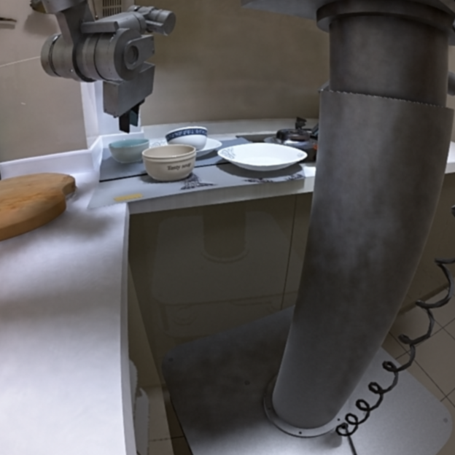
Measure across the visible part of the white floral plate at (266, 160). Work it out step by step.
Actual span ≈ 21.4 cm
Edges: (220, 156), (306, 156)
Span in the image = 306 − 220 = 86 px
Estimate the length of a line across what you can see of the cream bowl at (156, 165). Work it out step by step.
Actual span ≈ 11.5 cm
Edges: (143, 162), (195, 162)
Span in the image = 195 − 143 = 52 px
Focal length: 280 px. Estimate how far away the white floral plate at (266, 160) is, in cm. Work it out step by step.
Distance = focal length × actual span ÷ span in the image = 280 × 21.4 ÷ 86 = 69.7 cm
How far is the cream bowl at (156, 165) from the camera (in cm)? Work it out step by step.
Distance = focal length × actual span ÷ span in the image = 280 × 11.5 ÷ 52 = 61.9 cm
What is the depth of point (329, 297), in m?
0.300
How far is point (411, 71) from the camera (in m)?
0.187
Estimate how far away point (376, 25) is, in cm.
18.8
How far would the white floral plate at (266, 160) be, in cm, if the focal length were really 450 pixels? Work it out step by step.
Distance = focal length × actual span ÷ span in the image = 450 × 21.4 ÷ 86 = 112.0 cm
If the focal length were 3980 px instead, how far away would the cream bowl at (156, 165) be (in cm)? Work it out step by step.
Distance = focal length × actual span ÷ span in the image = 3980 × 11.5 ÷ 52 = 880.2 cm
